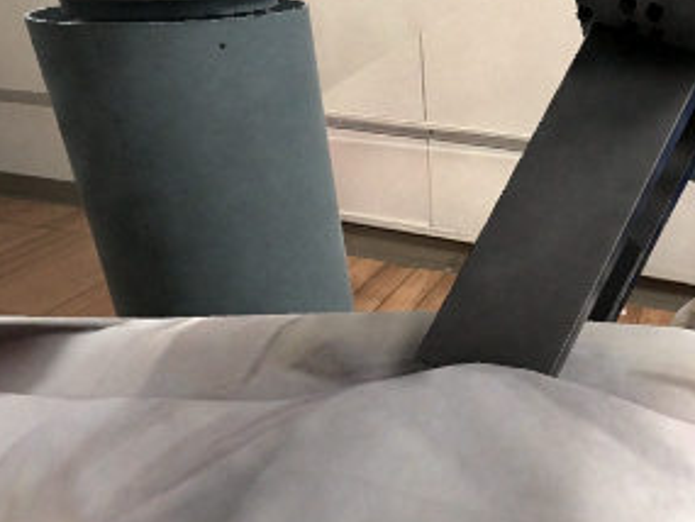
The surface at 549,179 appears at a camera distance of 144 mm.
Comparing the surface at 89,8 with the surface at 501,184, the nearer to the camera is the surface at 89,8.
The actual distance between the surface at 18,386 and the surface at 510,96 is close to 1580 mm.
The surface at 510,96 lies at roughly 1651 mm from the camera.
The surface at 125,103 lies at a distance from the surface at 501,184 of about 1457 mm.
The surface at 669,250 sits 1570 mm from the camera.
In camera coordinates, the surface at 125,103 has a depth of 426 mm.
The distance from the camera to the surface at 18,386 is 226 mm.
